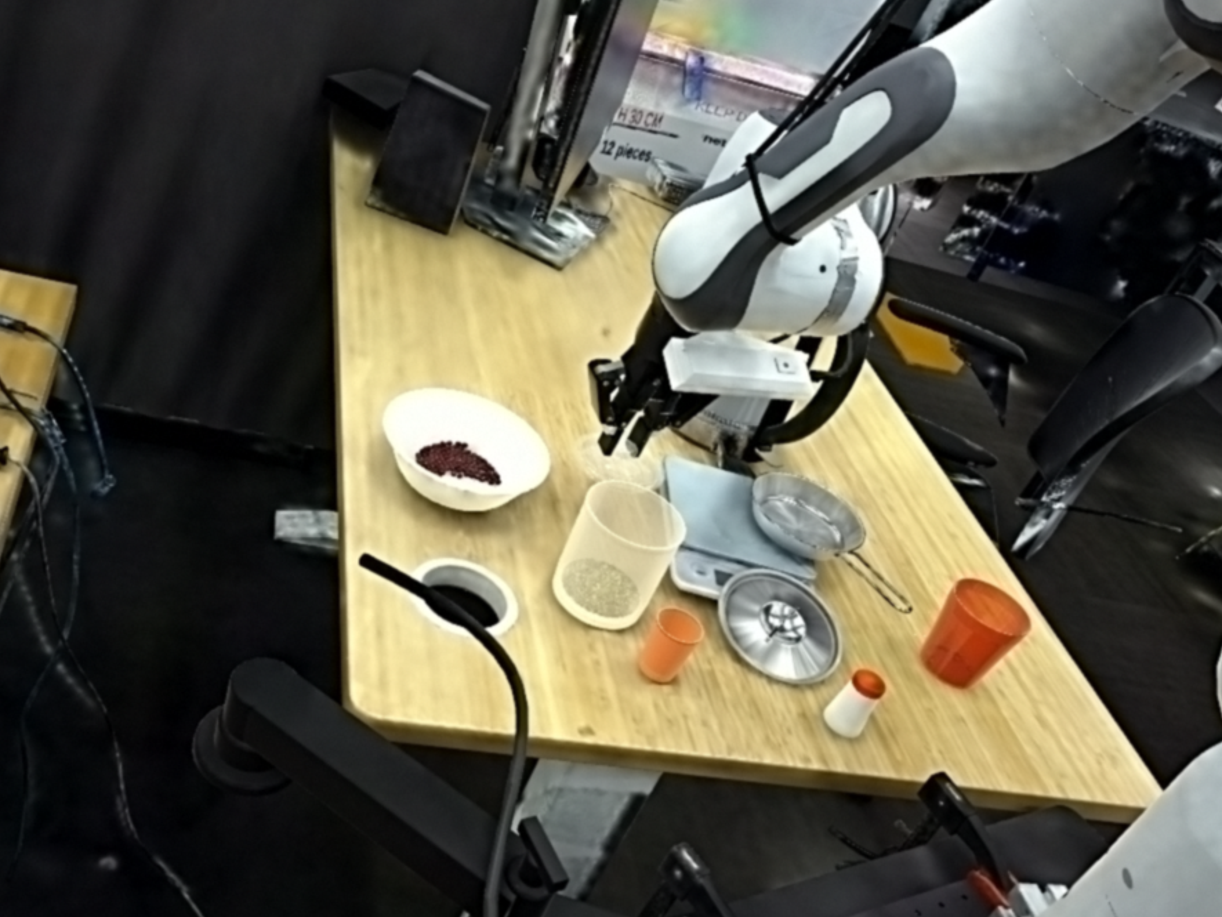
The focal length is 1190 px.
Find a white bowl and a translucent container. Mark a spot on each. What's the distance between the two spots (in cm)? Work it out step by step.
White bowl: pixel (450, 409), depth ≈ 114.9 cm
Translucent container: pixel (627, 533), depth ≈ 105.5 cm
Gap across the image ≈ 19.8 cm
Depth gap = 114.9 − 105.5 = 9.4 cm
Straight-line distance = √(gap across the image² + depth gap²) = √(19.8² + 9.4²) = 21.9 cm
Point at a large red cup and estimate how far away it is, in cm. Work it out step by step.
Pixel: (979, 645)
Edge pixels: (951, 686), (1001, 589)
Apparent size = √((1001 − 951)² + (686 − 589)²) = 109 px
Physical size ≈ 10.3 cm
Depth = focal length × physical size ÷ apparent size = 1190 × 10.3 ÷ 109 = 112.4 cm
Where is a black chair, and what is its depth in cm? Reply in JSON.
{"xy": [1139, 354], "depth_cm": 194.8}
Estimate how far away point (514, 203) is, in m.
1.656
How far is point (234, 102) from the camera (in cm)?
189.2
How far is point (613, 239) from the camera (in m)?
1.730
